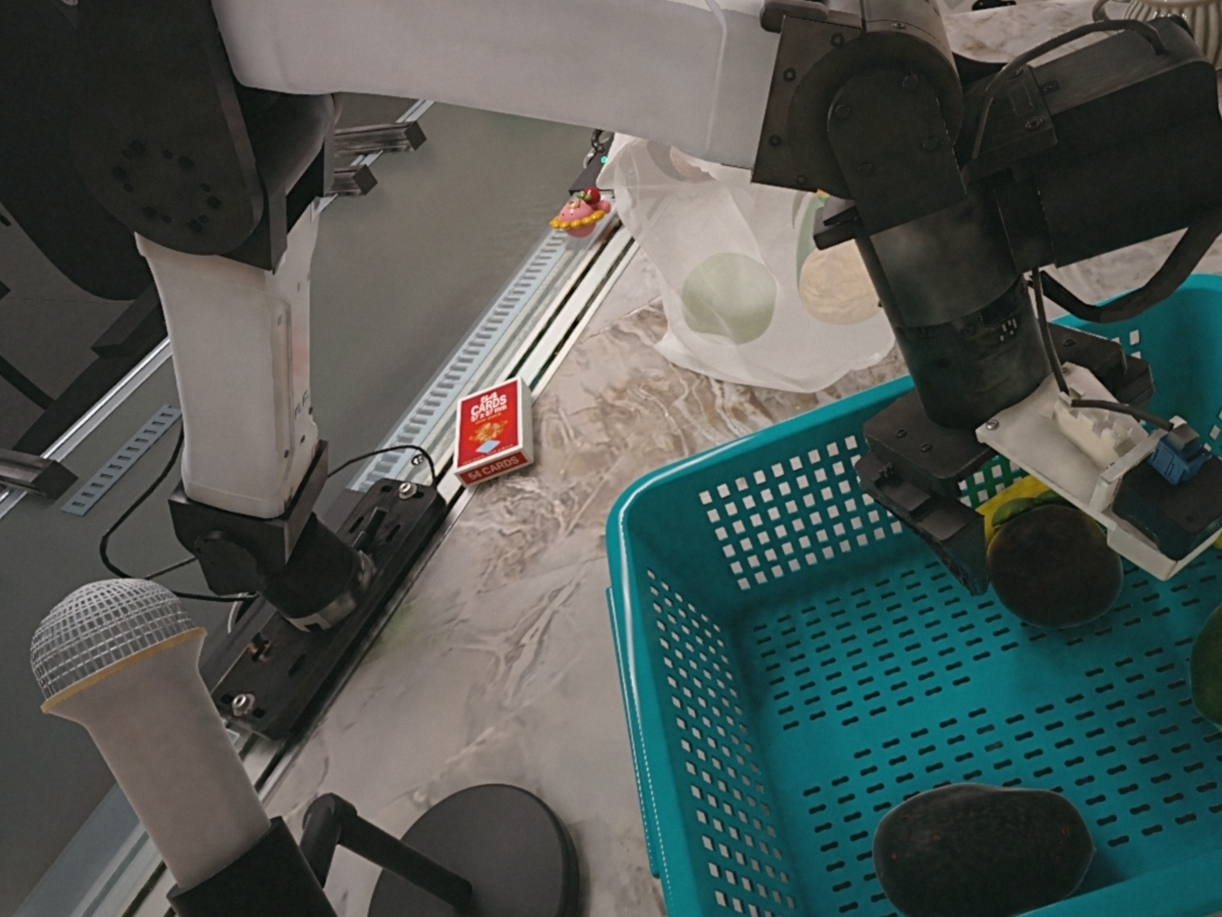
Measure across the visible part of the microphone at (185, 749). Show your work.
Real size ≈ 10.3 cm
Endpoints: (66, 596), (256, 840)
Apparent size = sqrt((256 - 66)^2 + (840 - 596)^2) = 309 px
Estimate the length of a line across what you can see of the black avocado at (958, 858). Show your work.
Real size ≈ 8.8 cm
Endpoints: (880, 884), (1082, 817)
Apparent size = sqrt((1082 - 880)^2 + (884 - 817)^2) = 213 px
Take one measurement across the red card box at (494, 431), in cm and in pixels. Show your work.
Real size ≈ 6.6 cm
Endpoints: (454, 446), (532, 417)
Apparent size = sqrt((532 - 454)^2 + (446 - 417)^2) = 83 px
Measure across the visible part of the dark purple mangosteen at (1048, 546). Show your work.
Real size ≈ 6.7 cm
Endpoints: (1035, 497), (1070, 627)
Apparent size = sqrt((1070 - 1035)^2 + (627 - 497)^2) = 135 px
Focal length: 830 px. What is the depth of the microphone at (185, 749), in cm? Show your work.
Depth = focal length * real size / apparent size = 830 * 10.3 / 309 = 27.7 cm
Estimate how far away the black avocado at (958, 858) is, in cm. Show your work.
Depth = focal length * real size / apparent size = 830 * 8.8 / 213 = 34.3 cm
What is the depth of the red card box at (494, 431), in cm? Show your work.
Depth = focal length * real size / apparent size = 830 * 6.6 / 83 = 66.0 cm
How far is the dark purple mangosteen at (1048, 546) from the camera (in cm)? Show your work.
Depth = focal length * real size / apparent size = 830 * 6.7 / 135 = 41.2 cm
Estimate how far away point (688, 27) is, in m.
0.257
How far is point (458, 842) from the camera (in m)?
0.438
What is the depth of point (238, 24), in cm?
26.4
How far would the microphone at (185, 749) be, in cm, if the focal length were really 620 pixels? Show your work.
Depth = focal length * real size / apparent size = 620 * 10.3 / 309 = 20.7 cm
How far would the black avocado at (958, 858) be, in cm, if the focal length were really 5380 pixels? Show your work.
Depth = focal length * real size / apparent size = 5380 * 8.8 / 213 = 222.3 cm
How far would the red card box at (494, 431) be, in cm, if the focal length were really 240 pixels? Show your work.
Depth = focal length * real size / apparent size = 240 * 6.6 / 83 = 19.1 cm
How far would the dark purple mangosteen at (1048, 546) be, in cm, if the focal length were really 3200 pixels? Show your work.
Depth = focal length * real size / apparent size = 3200 * 6.7 / 135 = 158.8 cm
